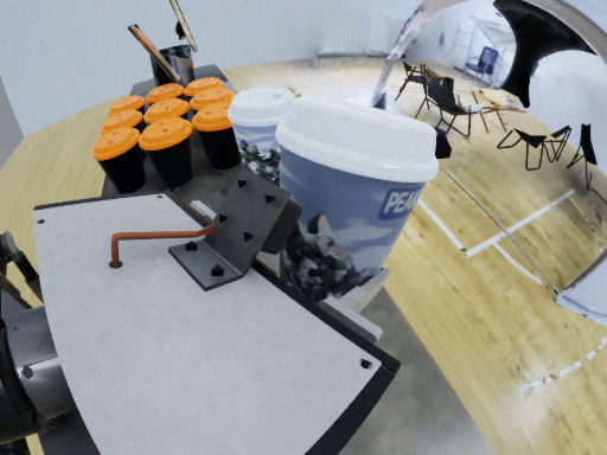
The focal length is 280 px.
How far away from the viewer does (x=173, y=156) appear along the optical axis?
38.2 centimetres

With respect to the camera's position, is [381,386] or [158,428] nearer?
[158,428]

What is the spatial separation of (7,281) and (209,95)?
0.80m

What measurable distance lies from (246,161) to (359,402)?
0.34m

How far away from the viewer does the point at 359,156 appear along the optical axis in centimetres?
11.0

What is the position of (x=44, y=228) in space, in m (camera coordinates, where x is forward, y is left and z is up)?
(0.083, 0.109, 0.000)

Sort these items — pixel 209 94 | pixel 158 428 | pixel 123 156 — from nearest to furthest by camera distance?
pixel 158 428
pixel 123 156
pixel 209 94

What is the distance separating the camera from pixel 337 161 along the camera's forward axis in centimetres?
11.2

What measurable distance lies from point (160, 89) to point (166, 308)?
611 millimetres

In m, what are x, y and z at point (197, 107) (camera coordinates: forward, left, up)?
(0.444, 0.188, 0.213)

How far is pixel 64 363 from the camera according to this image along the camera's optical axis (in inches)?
1.76

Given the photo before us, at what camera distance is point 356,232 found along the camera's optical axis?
0.441ft

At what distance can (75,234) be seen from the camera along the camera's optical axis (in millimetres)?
89

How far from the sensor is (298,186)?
0.14 metres

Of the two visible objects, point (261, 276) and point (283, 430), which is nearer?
point (283, 430)

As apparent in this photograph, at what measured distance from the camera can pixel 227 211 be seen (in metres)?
0.11

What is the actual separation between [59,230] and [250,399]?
0.10 meters
